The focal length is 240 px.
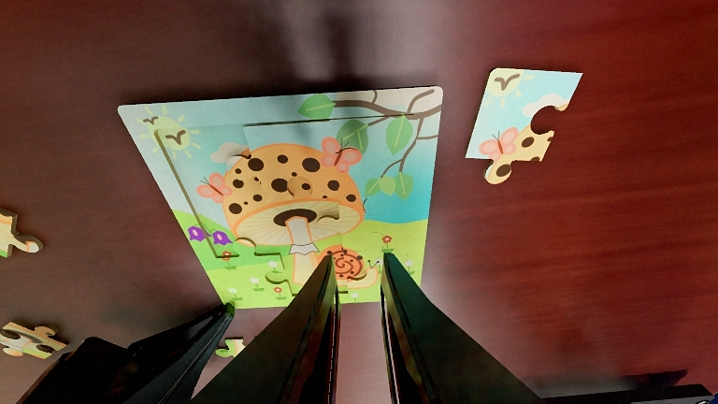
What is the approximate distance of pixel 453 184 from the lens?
0.136 metres

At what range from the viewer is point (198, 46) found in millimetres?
100

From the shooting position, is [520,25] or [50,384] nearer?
[520,25]

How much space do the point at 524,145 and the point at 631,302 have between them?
19.2cm

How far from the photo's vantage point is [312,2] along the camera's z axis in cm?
9.3

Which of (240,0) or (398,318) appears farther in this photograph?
(240,0)

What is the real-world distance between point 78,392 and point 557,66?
30.9 centimetres

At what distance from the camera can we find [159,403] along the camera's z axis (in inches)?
5.52

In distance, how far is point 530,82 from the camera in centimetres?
10.7

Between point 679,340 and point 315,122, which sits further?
point 679,340

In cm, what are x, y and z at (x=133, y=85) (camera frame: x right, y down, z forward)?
(-10.0, -5.2, 10.7)

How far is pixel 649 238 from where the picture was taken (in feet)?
0.526

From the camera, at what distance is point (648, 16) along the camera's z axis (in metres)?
0.098

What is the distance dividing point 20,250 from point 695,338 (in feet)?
1.796

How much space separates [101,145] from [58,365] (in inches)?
5.51

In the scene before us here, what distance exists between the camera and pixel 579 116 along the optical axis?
0.118 meters

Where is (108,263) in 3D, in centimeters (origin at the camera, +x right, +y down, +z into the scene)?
(-16.8, 4.1, 16.1)
